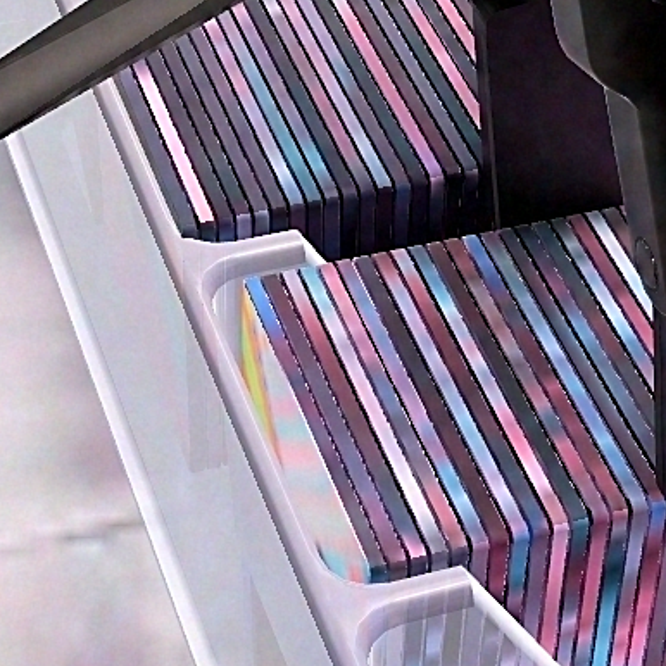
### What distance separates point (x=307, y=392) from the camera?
around 27.4cm

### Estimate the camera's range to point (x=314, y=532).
around 27.7cm

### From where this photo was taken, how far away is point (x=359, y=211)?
around 30.4cm

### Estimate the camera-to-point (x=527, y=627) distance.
around 27.0cm

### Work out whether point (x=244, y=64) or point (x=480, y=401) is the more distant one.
point (x=244, y=64)

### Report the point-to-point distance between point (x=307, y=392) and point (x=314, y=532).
around 1.6cm

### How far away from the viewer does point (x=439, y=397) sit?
around 27.4cm

